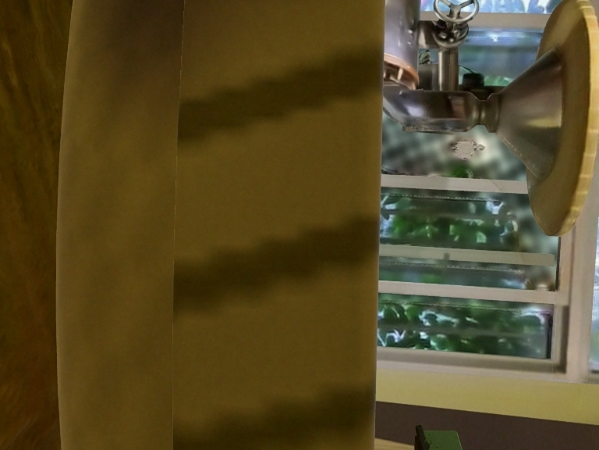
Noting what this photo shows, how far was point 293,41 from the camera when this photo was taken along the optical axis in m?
0.077

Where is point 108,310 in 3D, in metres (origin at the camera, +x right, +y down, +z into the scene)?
(-0.025, 0.011, 0.091)

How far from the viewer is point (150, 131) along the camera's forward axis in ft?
0.281

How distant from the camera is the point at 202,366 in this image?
0.078m

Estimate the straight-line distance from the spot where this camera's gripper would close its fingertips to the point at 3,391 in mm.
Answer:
146

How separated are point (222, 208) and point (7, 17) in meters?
0.202

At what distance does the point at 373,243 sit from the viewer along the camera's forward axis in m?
0.077

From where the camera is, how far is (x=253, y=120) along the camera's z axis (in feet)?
0.253

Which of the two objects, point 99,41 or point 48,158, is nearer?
point 99,41

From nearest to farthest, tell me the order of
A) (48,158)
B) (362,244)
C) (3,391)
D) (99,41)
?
1. (362,244)
2. (99,41)
3. (3,391)
4. (48,158)

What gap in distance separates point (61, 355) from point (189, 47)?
0.052 metres

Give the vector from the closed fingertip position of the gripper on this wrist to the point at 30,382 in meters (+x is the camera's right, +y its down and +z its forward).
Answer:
(-0.106, 0.009, 0.117)

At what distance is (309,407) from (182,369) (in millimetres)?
15

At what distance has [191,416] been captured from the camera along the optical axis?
79 millimetres

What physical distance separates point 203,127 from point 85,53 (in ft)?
0.105

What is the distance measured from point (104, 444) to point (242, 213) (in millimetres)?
41

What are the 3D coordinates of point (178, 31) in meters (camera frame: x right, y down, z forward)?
(-0.015, -0.023, 0.083)

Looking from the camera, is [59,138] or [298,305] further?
[59,138]

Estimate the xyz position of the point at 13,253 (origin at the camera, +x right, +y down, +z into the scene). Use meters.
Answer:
(-0.105, 0.010, 0.253)

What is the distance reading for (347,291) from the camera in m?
0.076

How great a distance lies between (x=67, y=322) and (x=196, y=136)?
3.9 centimetres

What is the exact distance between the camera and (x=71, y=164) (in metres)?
0.099

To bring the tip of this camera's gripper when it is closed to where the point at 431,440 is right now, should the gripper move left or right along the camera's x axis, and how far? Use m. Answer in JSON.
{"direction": "right", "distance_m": 0.028}

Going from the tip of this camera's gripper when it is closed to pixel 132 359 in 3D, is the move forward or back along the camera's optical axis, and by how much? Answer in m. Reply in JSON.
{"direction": "back", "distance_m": 0.066}

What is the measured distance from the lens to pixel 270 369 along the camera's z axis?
0.077 metres

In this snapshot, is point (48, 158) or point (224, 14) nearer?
point (224, 14)

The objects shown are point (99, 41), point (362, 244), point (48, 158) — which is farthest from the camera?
point (48, 158)
